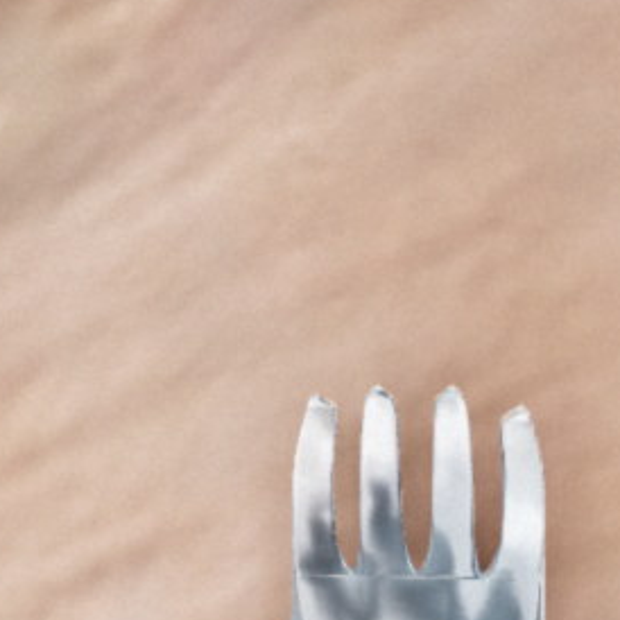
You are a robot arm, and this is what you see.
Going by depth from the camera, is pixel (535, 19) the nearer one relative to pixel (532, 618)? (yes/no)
No
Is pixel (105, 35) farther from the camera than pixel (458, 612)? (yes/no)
Yes
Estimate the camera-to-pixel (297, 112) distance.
I'd estimate 17.3 cm.
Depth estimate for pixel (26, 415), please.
Depth: 17.3 cm.
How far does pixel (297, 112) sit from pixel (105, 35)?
Best guess: 2.5 cm.
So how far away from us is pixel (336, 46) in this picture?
It's 17.3 cm away.
